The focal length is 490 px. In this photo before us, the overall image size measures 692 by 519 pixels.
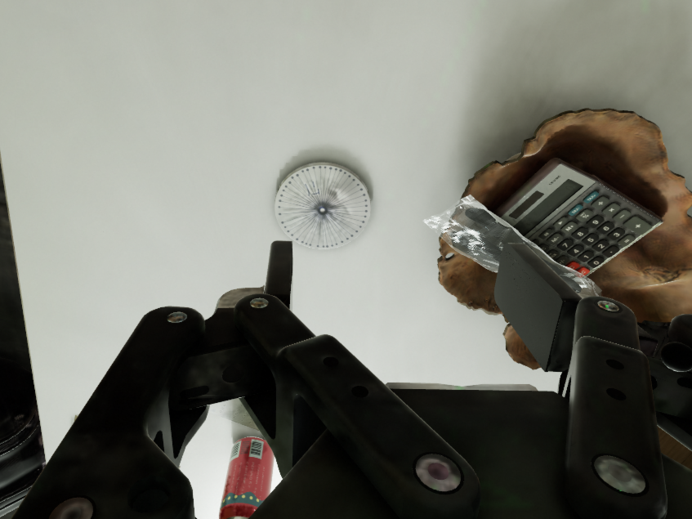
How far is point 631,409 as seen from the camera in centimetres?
8.8

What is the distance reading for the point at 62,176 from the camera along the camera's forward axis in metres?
0.503

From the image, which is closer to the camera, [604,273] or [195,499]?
[604,273]

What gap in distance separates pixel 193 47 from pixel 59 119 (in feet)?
0.538

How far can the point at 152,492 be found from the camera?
0.074 m

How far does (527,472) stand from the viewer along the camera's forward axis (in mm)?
82

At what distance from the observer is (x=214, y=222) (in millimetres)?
541

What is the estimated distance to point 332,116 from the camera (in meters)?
0.476

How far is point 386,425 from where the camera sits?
7.9 cm

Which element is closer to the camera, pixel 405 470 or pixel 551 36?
pixel 405 470

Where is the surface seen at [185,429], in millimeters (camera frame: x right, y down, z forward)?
(-36, 38, 110)

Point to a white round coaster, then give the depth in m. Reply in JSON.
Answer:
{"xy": [300, 201], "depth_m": 0.520}

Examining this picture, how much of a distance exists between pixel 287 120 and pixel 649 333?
1.309ft

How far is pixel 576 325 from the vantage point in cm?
11.9

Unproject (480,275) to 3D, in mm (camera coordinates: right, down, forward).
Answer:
(141, 15, 548)

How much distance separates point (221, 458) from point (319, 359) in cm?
77.4

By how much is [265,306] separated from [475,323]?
549 millimetres
